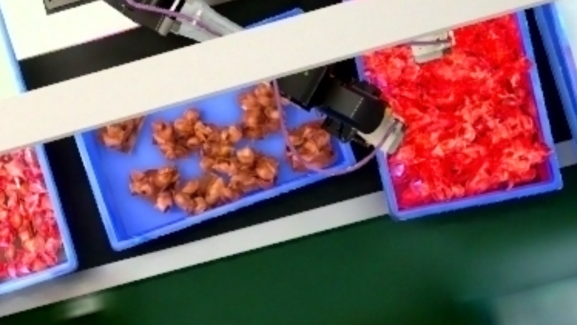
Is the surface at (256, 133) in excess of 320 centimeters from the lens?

No.

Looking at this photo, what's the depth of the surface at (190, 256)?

I'd estimate 246 centimeters.

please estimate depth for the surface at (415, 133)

It's 237 centimeters away.

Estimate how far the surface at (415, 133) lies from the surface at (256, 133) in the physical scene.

Close to 27 centimeters.

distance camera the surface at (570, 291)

243 centimeters from the camera.

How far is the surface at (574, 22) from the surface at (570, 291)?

Around 45 centimeters, point to point.

